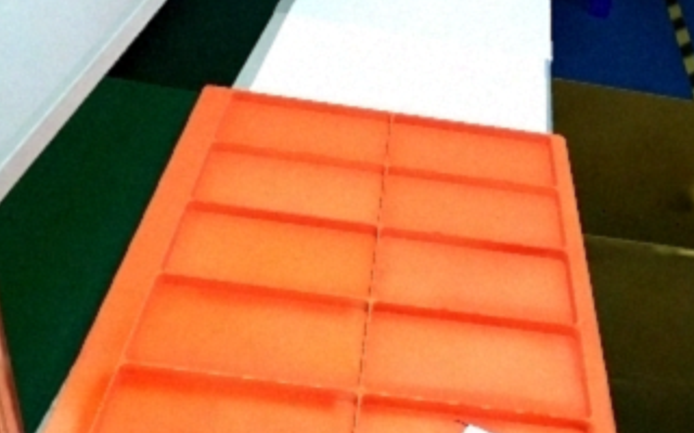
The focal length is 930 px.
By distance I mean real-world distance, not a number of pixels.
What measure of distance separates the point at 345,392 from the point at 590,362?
0.195m

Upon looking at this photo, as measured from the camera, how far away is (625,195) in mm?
1460

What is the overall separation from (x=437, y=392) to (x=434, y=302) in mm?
101

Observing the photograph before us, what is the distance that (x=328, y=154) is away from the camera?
36.76 inches

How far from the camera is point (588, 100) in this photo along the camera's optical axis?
1377 millimetres

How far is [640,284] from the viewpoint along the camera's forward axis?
3.586ft

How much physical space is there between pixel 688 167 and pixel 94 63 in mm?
1053

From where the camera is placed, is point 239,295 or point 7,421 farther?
point 239,295

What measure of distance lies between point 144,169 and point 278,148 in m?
0.132

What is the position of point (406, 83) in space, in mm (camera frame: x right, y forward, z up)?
(73, 1112, 159)

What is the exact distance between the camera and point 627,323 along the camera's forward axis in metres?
1.134

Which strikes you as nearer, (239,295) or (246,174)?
(239,295)

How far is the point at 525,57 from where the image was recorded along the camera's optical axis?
1.202 m

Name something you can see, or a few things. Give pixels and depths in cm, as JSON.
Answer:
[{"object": "orange tray", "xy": [387, 269], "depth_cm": 79.9}]

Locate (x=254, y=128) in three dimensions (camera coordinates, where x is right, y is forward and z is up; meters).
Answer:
(-0.092, 0.959, 0.089)

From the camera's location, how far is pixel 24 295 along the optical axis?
769 millimetres

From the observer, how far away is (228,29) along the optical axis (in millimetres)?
1188
